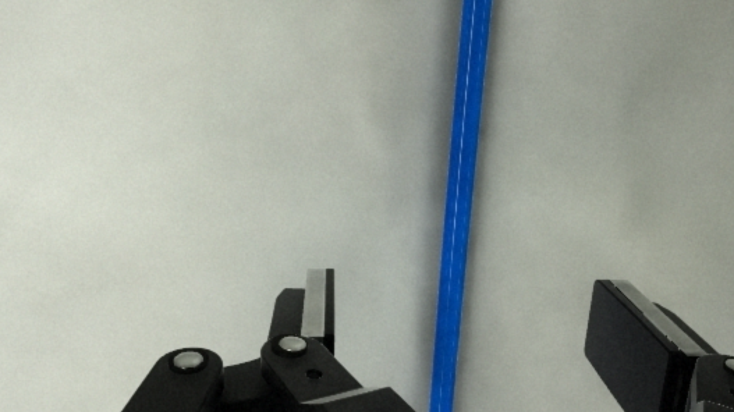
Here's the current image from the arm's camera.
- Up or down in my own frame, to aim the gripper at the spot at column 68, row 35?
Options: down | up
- up
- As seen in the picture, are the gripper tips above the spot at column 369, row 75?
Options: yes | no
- no
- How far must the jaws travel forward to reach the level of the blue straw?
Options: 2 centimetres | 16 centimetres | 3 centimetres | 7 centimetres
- 3 centimetres
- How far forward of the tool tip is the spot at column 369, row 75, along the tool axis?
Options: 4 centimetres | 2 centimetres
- 4 centimetres
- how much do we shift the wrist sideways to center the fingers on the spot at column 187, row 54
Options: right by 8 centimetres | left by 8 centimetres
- left by 8 centimetres
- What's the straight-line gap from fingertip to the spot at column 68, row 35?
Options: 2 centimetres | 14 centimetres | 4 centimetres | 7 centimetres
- 14 centimetres
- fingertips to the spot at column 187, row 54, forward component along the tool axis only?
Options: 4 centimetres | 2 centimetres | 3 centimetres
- 4 centimetres
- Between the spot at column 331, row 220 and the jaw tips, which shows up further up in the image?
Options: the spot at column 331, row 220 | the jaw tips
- the spot at column 331, row 220
